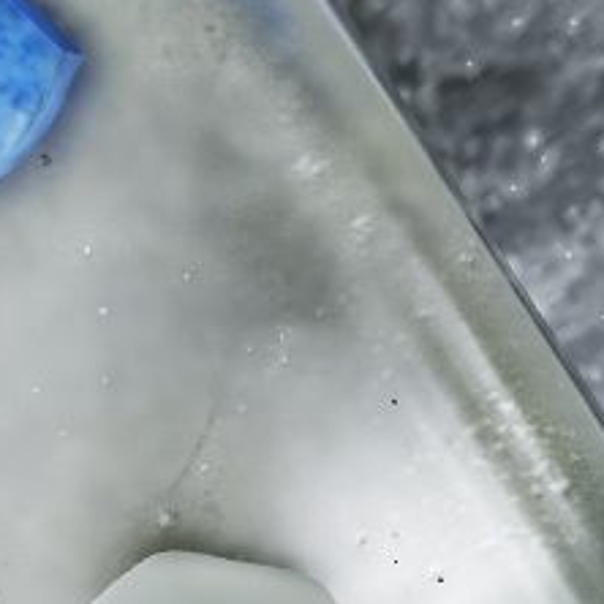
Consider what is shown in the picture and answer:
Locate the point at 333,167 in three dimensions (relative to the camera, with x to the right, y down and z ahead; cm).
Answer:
(0.8, -3.4, 34.3)

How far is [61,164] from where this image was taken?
0.35m

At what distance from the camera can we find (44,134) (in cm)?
34.6

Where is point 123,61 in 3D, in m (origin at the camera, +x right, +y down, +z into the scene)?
(-0.045, -0.060, 0.342)

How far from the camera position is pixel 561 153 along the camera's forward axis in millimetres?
202

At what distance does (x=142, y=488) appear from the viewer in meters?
0.36

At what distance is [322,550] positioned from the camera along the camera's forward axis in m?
0.36

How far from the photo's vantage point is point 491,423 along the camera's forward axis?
1.155 ft

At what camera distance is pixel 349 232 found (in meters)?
0.35

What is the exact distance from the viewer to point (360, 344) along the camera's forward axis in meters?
0.35

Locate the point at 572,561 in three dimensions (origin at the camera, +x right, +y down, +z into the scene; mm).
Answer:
(72, 69, 356)

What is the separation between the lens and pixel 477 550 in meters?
0.36
